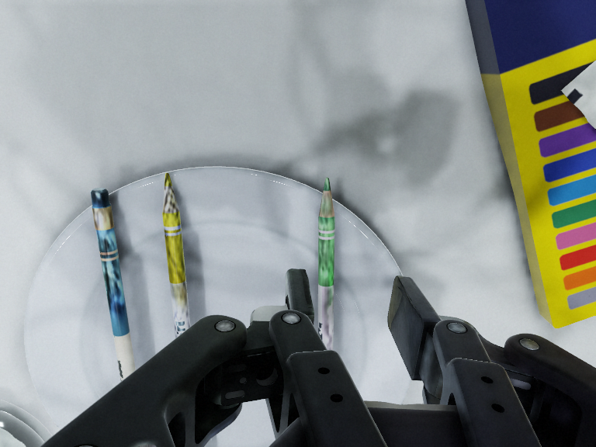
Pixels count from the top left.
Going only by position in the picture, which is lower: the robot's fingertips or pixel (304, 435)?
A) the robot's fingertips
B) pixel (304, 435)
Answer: B) pixel (304, 435)
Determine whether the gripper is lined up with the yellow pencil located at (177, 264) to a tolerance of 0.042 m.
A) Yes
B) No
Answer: B) No
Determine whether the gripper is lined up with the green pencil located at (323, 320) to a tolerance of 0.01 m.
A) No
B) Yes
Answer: A) No
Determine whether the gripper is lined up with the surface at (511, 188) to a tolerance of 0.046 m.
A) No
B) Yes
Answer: A) No
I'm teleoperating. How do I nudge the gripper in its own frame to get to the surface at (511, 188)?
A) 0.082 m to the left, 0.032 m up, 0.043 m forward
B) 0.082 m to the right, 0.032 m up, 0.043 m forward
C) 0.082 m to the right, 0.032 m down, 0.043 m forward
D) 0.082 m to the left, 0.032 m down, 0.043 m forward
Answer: B) 0.082 m to the right, 0.032 m up, 0.043 m forward
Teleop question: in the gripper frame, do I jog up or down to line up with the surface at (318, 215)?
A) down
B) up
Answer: B) up
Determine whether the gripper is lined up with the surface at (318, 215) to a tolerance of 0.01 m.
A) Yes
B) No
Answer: B) No
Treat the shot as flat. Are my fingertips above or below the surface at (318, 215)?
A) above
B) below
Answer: B) below
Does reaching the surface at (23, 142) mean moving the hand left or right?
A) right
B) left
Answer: B) left
